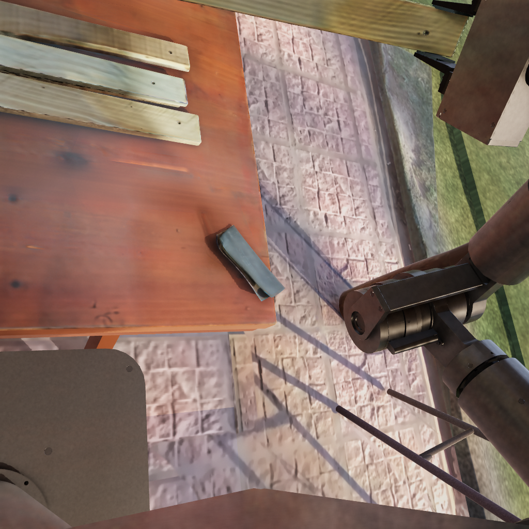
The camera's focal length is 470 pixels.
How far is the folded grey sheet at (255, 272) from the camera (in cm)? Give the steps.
Actual size ≈ 12.9 cm
Edge pixels: (222, 231), (274, 296)
Size in the image = √((274 - 222)² + (296 - 231)²) = 83 px
Distance from the camera = focal length × actual size / size in the image = 470 × 12.9 / 83 = 73.0 cm
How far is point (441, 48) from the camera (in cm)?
54.8
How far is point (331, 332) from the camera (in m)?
1.76
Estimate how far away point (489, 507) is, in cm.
118.6
